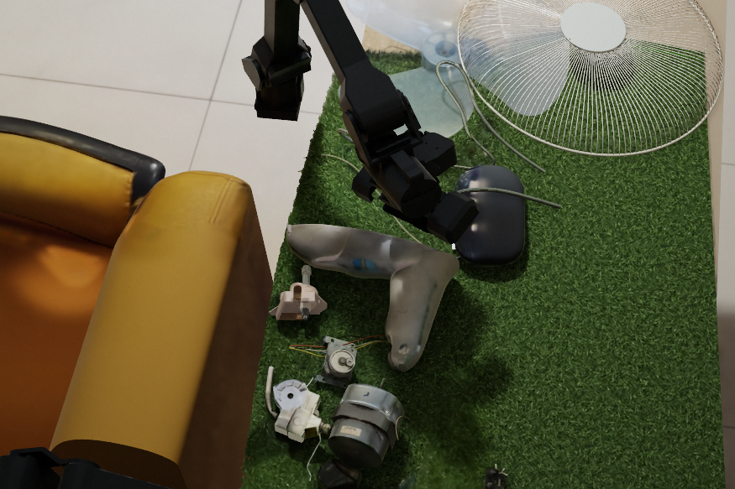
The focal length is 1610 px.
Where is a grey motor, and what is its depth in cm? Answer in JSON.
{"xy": [370, 409], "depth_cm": 202.6}
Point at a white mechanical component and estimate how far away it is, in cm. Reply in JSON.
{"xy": [293, 424], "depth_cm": 206.7}
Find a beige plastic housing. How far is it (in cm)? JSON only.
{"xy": [296, 303], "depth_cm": 219.3}
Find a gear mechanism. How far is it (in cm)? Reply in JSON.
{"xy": [341, 364], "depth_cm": 212.1}
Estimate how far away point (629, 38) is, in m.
2.437
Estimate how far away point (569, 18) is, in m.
2.449
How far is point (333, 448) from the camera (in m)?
2.042
